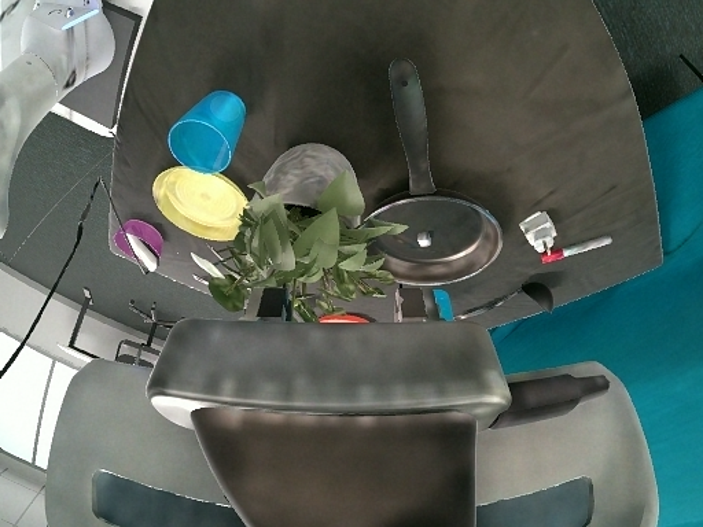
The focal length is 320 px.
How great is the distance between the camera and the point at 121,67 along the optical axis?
1.231 feet

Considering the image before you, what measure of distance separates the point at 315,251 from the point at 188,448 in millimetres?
216

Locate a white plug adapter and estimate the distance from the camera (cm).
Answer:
(534, 233), 43.8 cm

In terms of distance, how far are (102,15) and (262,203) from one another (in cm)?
48.5

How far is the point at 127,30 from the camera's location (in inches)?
12.53

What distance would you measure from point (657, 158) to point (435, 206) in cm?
70.5

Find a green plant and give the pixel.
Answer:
(295,194)

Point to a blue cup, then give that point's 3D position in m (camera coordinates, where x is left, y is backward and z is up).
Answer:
[201,128], at (0.183, -0.334, 0.165)

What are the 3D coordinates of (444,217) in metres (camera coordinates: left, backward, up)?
(-0.143, -0.473, 0.071)

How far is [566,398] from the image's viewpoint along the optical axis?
0.061 m

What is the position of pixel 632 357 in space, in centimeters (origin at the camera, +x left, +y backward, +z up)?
(-60.9, -47.9, -20.4)

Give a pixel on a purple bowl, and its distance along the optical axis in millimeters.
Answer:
(143,232), 539 millimeters

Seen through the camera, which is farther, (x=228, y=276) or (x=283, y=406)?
(x=228, y=276)

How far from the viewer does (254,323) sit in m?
0.074

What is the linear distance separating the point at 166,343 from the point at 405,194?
15.01 inches

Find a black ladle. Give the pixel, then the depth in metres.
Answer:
(541, 290), 0.570 metres

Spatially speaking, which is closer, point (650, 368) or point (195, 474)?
point (195, 474)

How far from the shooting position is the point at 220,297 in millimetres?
249

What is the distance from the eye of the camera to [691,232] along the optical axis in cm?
44.8

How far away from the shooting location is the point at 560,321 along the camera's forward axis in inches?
27.47

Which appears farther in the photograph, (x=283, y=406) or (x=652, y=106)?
(x=652, y=106)

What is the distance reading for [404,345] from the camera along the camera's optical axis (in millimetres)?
69
